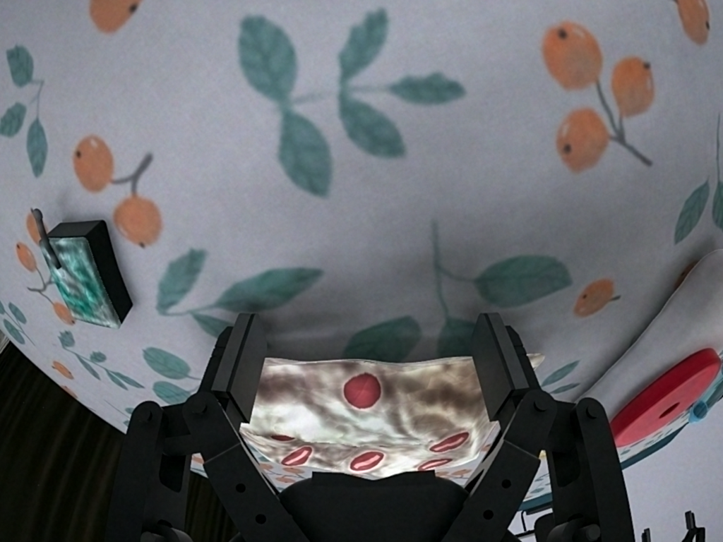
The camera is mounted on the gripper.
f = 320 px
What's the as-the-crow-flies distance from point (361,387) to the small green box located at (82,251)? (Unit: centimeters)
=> Roughly 12.2 centimeters
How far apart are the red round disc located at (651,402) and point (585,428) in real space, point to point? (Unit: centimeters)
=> Roughly 10.5 centimeters
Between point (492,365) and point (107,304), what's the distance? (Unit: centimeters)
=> Roughly 15.3 centimeters
